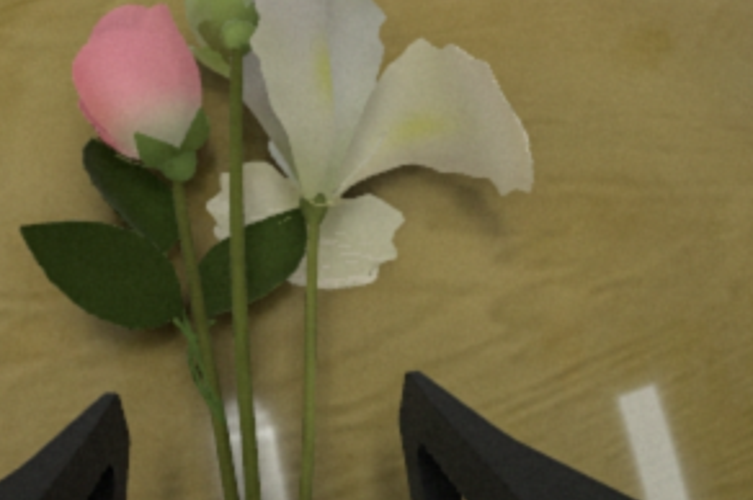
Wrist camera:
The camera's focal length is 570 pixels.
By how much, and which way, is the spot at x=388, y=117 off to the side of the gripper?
4.4 centimeters to the right
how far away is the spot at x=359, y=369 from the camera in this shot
17.5 centimeters
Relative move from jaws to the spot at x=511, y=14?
13.1 centimeters to the right, 6.3 centimeters up, 19.4 centimeters forward
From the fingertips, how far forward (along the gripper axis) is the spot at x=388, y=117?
9.7 centimeters
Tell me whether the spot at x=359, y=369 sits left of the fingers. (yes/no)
no
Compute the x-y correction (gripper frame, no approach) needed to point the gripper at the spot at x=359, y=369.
3.0 centimeters to the right, 3.6 centimeters down
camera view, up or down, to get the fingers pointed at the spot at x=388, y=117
up
